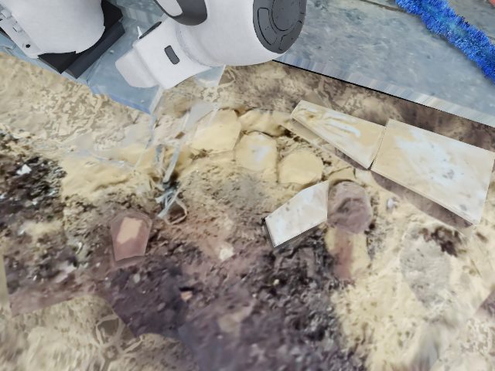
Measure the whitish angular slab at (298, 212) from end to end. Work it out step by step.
Real size ~ 14.1 cm
Opposite edges: (268, 229), (327, 198)
Apparent size = sqrt((327 - 268)**2 + (229 - 198)**2) = 67 px
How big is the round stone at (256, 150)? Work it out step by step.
Real size ~ 9.2 cm
Opposite edges: (235, 150), (276, 150)
Apparent size = 276 - 235 = 41 px
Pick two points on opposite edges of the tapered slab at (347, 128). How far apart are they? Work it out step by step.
Real size ~ 18.2 cm
Opposite edges: (309, 102), (378, 149)
Apparent size = sqrt((378 - 309)**2 + (149 - 102)**2) = 83 px
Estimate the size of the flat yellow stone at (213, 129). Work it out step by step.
Real size ~ 9.4 cm
Opposite edges: (198, 123), (237, 138)
Apparent size = sqrt((237 - 198)**2 + (138 - 123)**2) = 42 px
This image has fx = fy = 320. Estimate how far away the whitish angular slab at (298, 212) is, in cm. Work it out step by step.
Depth = focal length * real size / apparent size = 320 * 14.1 / 67 = 67.3 cm
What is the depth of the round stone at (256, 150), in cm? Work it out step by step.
Depth = focal length * real size / apparent size = 320 * 9.2 / 41 = 71.8 cm
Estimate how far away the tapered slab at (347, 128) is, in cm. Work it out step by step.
Depth = focal length * real size / apparent size = 320 * 18.2 / 83 = 70.2 cm
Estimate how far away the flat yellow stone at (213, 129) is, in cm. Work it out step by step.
Depth = focal length * real size / apparent size = 320 * 9.4 / 42 = 71.6 cm
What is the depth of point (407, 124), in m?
0.692
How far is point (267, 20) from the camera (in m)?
0.271
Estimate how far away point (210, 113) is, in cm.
71.9
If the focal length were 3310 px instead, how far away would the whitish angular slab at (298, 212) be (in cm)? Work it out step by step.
Depth = focal length * real size / apparent size = 3310 * 14.1 / 67 = 696.6 cm
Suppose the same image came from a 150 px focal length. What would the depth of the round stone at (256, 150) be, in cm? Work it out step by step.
Depth = focal length * real size / apparent size = 150 * 9.2 / 41 = 33.7 cm
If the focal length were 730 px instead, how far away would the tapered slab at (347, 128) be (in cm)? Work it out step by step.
Depth = focal length * real size / apparent size = 730 * 18.2 / 83 = 160.1 cm
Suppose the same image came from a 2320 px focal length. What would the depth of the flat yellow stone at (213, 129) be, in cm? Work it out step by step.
Depth = focal length * real size / apparent size = 2320 * 9.4 / 42 = 519.2 cm
